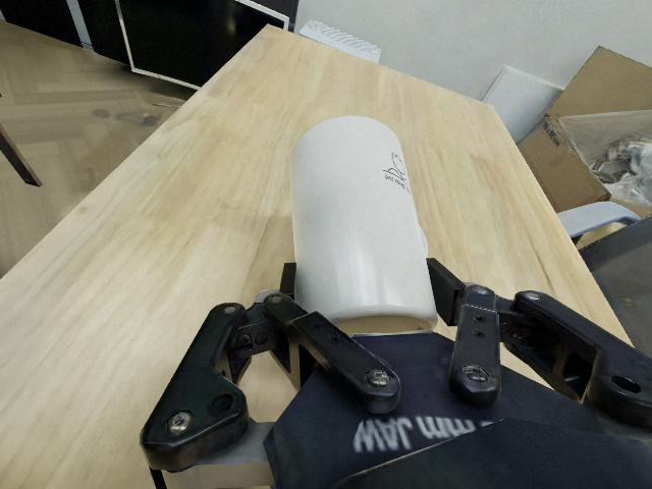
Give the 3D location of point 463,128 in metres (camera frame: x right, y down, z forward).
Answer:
(0.241, -0.205, 0.500)

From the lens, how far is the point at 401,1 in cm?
122.3

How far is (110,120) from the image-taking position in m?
1.219

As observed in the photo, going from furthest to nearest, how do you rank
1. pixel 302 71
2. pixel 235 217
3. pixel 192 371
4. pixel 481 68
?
pixel 481 68
pixel 302 71
pixel 235 217
pixel 192 371

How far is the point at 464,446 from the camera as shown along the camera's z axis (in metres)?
0.040

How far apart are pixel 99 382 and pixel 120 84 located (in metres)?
1.817

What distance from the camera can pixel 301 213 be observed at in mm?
160

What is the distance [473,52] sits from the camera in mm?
1332

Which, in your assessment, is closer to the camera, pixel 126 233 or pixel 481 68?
pixel 126 233

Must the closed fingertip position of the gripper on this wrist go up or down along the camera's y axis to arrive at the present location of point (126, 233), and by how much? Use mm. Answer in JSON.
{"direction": "up", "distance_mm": 23}

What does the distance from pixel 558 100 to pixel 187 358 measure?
1686mm

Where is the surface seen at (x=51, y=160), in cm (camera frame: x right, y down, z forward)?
(-104.1, -31.8, 100.6)

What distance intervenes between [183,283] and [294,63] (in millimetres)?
442

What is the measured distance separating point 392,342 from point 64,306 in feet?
0.633

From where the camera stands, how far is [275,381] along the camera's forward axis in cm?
17.1

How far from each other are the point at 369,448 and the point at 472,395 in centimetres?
2.9

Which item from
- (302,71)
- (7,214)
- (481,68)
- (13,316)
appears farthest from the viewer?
(481,68)

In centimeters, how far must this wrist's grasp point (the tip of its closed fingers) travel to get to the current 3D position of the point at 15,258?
110.7

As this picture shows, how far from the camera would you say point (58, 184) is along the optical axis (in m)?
0.954

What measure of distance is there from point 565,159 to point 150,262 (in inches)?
57.18

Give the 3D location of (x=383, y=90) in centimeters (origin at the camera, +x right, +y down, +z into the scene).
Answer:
(10.3, -28.1, 50.9)

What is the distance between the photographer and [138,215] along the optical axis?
0.212 m

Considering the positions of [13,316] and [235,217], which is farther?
[235,217]

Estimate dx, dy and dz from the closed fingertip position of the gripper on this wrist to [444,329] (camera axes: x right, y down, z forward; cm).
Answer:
(7.8, 5.5, 5.8)

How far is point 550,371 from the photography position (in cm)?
10.9

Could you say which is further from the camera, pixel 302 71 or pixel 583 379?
pixel 302 71

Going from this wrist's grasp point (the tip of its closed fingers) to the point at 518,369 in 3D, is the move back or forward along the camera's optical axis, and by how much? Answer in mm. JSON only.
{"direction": "forward", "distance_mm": 55}
